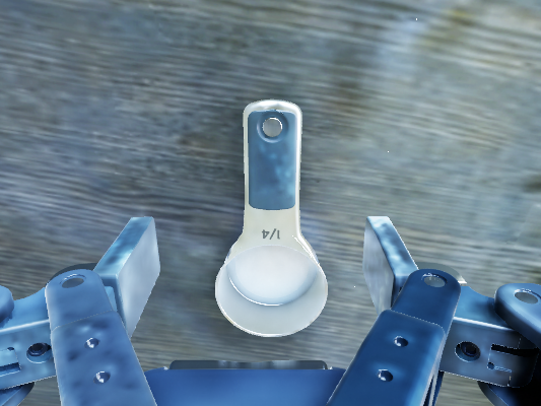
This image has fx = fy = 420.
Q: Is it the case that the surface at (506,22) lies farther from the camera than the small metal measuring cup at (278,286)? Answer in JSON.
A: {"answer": false}
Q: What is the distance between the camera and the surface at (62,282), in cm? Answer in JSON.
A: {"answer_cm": 9.9}
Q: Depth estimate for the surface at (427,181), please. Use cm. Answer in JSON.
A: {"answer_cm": 22.5}
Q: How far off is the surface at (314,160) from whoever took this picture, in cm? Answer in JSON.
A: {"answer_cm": 22.1}
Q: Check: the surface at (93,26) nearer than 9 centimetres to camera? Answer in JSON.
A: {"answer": false}
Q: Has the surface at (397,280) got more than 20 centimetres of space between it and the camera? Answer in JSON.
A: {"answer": false}
